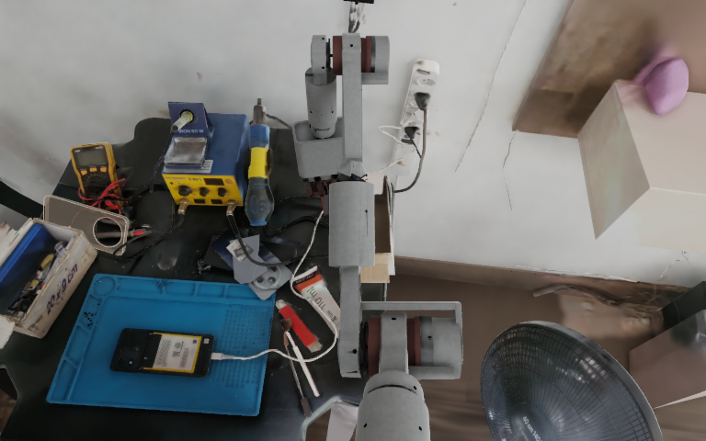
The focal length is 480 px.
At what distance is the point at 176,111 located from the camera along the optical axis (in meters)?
0.938

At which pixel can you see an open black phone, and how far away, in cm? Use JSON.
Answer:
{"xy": [162, 352], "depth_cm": 84.3}

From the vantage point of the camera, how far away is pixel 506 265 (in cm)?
164.5

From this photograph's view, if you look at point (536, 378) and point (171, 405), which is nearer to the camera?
point (171, 405)

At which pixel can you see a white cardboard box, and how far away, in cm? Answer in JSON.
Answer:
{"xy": [39, 324], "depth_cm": 83.2}

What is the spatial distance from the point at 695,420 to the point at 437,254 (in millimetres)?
977

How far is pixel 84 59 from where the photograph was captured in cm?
107.7

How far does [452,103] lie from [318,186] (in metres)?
0.446

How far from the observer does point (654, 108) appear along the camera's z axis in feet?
2.832

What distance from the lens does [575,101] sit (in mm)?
980

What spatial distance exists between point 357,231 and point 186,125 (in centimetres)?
57.6

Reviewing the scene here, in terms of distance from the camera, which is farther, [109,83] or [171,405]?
[109,83]

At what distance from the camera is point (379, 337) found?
509 millimetres

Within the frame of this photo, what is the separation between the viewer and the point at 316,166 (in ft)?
2.357

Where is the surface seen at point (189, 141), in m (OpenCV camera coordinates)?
(-0.329, -0.160, 0.964)

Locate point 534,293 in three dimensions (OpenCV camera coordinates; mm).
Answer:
(659, 265, 1738)

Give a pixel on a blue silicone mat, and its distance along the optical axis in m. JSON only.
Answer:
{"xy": [205, 302], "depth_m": 0.902}

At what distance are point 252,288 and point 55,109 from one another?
78.3 centimetres

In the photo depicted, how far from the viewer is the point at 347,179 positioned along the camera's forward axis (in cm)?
54.9

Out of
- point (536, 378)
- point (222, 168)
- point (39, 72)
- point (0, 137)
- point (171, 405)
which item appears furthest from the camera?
point (0, 137)
